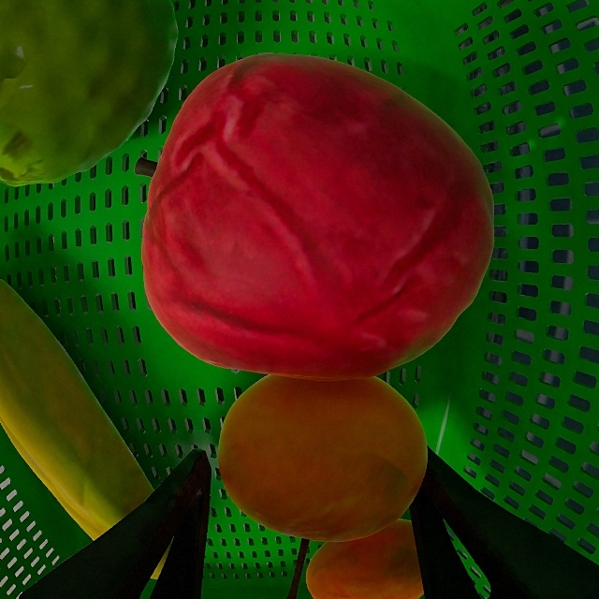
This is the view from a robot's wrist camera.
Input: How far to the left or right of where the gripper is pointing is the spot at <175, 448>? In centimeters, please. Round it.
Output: left by 5
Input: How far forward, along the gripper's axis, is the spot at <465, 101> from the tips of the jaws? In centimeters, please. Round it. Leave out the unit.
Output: 4
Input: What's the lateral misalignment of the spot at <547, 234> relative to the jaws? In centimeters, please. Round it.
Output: right by 7
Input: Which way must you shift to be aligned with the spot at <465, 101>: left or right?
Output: right
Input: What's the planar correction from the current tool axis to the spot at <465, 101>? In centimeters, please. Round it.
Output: right by 6 and up by 12
